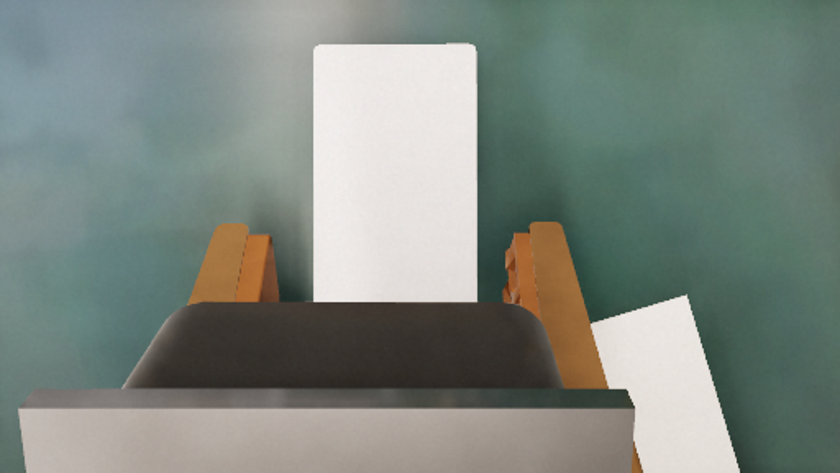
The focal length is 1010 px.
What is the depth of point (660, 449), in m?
0.148
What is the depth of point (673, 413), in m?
0.148
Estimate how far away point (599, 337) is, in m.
0.148
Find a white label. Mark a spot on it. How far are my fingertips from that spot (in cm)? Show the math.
Where the fingertips would meet: pixel (389, 264), depth ≈ 13.6 cm
White label: pixel (422, 199), depth ≈ 14.8 cm
Ahead = object depth - fingertip depth = 14.8 - 13.6 = 1.2 cm
Right of the fingertips ≈ 0.4 cm
Down from the fingertips ≈ -0.9 cm
Straight-line distance = √(ahead² + right² + down²) = √(1.2² + 0.4² + (-0.9)²) = 1.6 cm
